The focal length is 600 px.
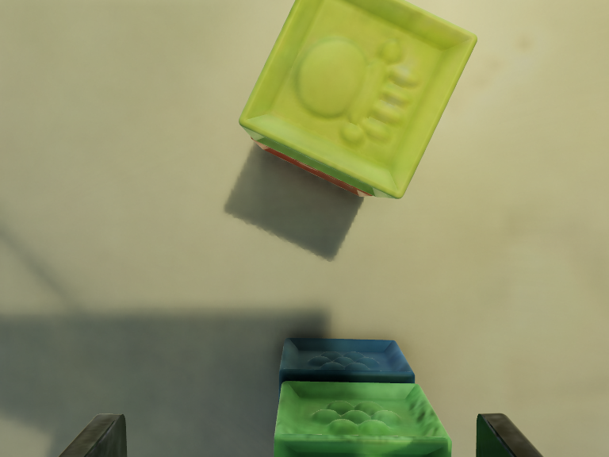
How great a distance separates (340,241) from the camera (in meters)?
0.291

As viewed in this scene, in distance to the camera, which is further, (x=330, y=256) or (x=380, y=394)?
(x=330, y=256)

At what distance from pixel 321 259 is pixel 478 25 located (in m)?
0.134

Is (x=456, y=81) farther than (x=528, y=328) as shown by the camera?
No

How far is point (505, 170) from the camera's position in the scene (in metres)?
0.289

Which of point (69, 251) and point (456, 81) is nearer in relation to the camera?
point (456, 81)

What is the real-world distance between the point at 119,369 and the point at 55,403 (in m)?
0.036

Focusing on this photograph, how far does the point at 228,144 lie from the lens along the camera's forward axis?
0.946 ft

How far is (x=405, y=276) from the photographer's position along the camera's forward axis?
292 millimetres

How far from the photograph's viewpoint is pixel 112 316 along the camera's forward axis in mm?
294

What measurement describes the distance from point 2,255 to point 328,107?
19.6 centimetres

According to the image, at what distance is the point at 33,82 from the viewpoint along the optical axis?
11.29 inches

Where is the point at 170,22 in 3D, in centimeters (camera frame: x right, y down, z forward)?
(-6.3, -9.7, 28.5)

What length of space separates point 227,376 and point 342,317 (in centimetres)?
6.3

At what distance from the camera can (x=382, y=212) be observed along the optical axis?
29.0 centimetres

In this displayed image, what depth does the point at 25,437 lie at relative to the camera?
0.297 metres

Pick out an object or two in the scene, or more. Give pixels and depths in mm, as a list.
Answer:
- yellow-green building block [381,121]: 183 mm

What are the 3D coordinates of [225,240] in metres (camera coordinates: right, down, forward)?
(-0.038, 0.006, 0.291)
